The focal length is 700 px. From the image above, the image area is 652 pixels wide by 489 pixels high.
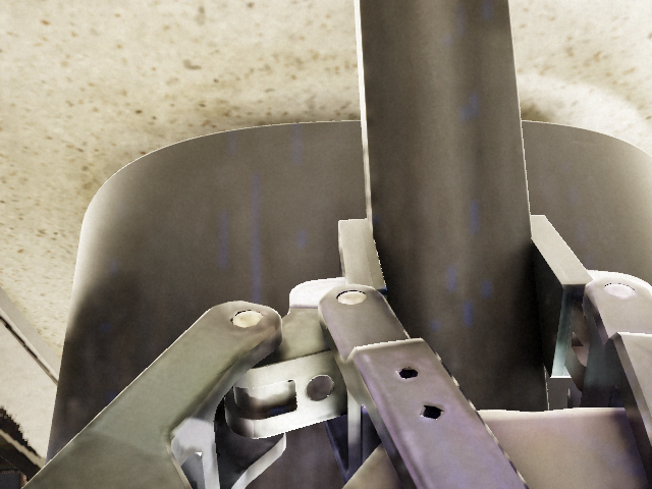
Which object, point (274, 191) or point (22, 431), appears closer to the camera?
point (274, 191)

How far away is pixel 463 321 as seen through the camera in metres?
0.146

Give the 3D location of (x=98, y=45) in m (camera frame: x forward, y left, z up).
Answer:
(0.239, 0.078, 0.068)

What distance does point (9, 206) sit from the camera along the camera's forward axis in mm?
309

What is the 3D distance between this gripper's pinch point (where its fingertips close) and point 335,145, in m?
0.079

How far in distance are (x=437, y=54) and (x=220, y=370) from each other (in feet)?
0.310

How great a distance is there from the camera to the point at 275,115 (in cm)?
26.9

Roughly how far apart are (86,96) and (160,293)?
0.089m

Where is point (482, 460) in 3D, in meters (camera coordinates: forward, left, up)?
(0.080, -0.018, -0.025)

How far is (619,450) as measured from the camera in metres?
0.090

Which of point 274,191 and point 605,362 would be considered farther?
point 274,191

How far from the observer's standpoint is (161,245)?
0.228 metres

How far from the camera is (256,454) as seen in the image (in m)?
0.121

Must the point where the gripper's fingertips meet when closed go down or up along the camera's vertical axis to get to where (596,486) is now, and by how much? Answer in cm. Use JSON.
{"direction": "down", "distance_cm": 2.7}

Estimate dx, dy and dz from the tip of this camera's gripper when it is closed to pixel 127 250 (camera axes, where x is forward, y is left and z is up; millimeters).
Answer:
(63, 94, 0)

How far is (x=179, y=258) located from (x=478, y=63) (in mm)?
111

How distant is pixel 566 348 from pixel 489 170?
42mm

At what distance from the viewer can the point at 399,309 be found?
14.7 cm

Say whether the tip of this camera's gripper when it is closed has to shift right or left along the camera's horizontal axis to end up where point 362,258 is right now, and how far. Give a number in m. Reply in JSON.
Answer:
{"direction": "left", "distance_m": 0.020}

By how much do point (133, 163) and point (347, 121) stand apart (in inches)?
3.14

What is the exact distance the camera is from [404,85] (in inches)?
6.31

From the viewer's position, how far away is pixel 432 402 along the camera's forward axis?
90 millimetres

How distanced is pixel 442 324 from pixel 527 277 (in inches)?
0.86

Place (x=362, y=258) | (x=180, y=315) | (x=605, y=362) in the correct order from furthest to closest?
(x=180, y=315) → (x=362, y=258) → (x=605, y=362)

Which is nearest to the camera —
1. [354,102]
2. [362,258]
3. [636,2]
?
[362,258]

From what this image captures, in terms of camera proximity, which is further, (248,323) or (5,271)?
(5,271)

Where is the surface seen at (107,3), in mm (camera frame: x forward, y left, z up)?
(226, 70, 78)
